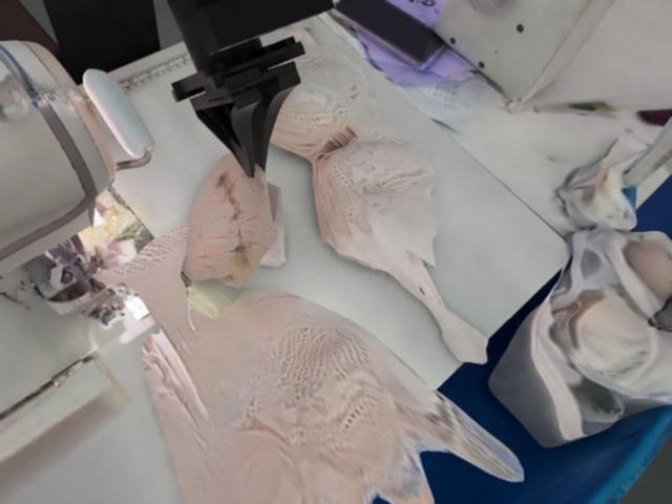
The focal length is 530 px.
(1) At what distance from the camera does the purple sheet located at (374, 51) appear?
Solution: Approx. 751mm
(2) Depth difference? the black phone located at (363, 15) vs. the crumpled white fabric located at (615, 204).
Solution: Approx. 148mm
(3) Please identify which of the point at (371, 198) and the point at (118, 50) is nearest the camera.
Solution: The point at (371, 198)
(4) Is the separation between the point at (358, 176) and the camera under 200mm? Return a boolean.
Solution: False
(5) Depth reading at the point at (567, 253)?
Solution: Approx. 640mm
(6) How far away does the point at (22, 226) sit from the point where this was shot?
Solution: Approx. 358mm
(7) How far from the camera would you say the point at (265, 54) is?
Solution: Approx. 403mm
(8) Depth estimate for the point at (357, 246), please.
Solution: Approx. 551mm
